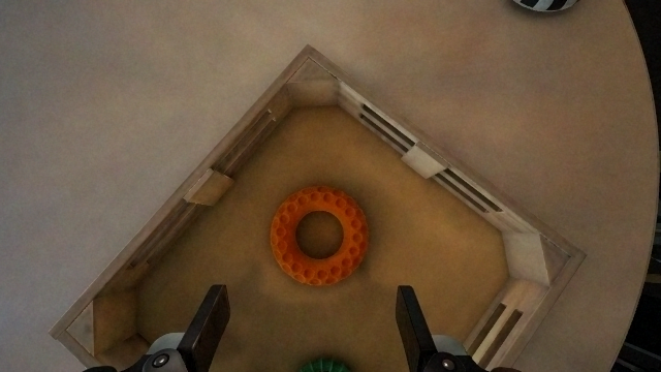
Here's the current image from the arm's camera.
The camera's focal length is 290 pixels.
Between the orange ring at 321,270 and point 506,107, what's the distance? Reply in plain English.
I get 0.25 meters.

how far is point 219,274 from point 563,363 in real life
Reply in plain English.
The distance is about 0.33 meters.

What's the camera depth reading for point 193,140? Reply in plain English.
0.29 meters from the camera.

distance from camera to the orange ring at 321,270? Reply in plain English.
Roughly 0.25 meters from the viewpoint.

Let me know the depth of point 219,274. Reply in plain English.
0.27 meters, roughly.

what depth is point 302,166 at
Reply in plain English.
That's 0.28 meters.

